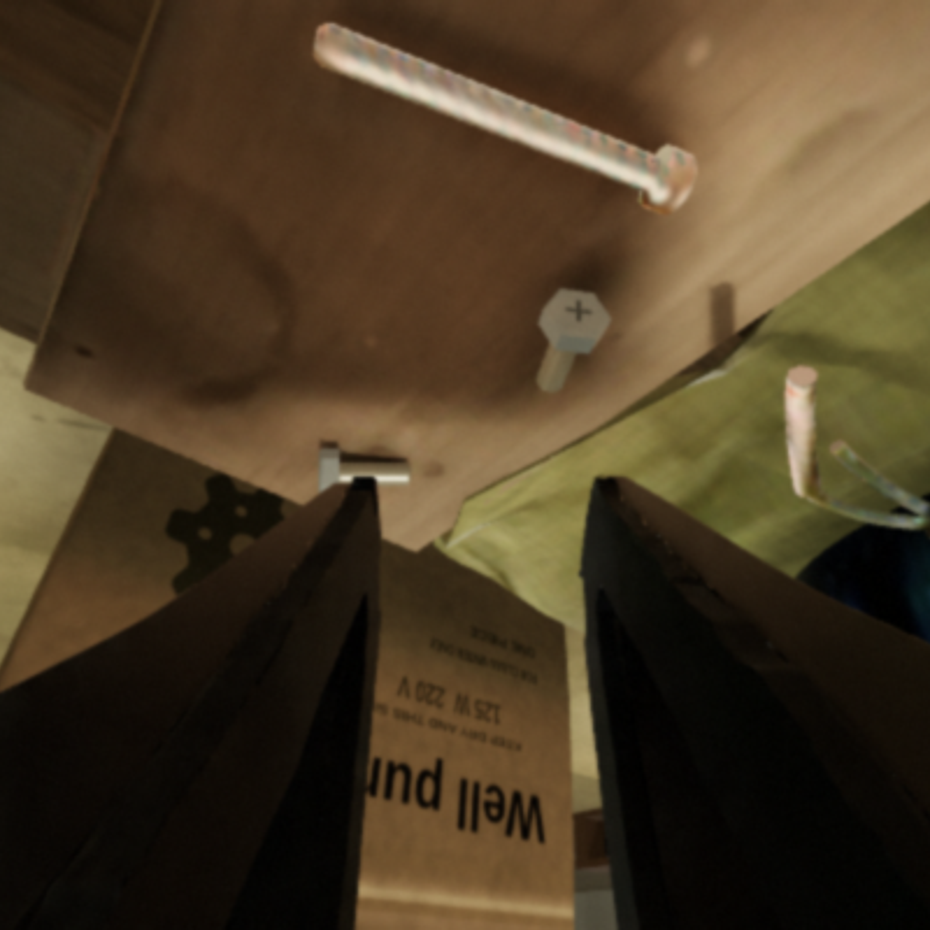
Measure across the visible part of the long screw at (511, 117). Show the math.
Actual size ≈ 4.9 cm
Edge pixels: (316, 39), (692, 190)
Size in the image = √((692 - 316)² + (190 - 39)²) = 405 px
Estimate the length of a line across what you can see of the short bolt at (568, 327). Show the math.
Actual size ≈ 1.5 cm
Edge pixels: (541, 364), (594, 293)
Size in the image = √((594 - 541)² + (364 - 293)²) = 89 px
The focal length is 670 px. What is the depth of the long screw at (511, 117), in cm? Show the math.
Distance = focal length · actual size / size in the image = 670 · 4.9 / 405 = 8.1 cm
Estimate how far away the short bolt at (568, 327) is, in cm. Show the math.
Distance = focal length · actual size / size in the image = 670 · 1.5 / 89 = 11.3 cm
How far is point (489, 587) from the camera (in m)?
0.536
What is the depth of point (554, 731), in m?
0.505
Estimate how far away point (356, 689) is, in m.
0.070
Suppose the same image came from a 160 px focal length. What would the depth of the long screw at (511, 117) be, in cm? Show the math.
Distance = focal length · actual size / size in the image = 160 · 4.9 / 405 = 1.9 cm
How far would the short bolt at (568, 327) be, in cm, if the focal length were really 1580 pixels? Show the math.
Distance = focal length · actual size / size in the image = 1580 · 1.5 / 89 = 26.6 cm
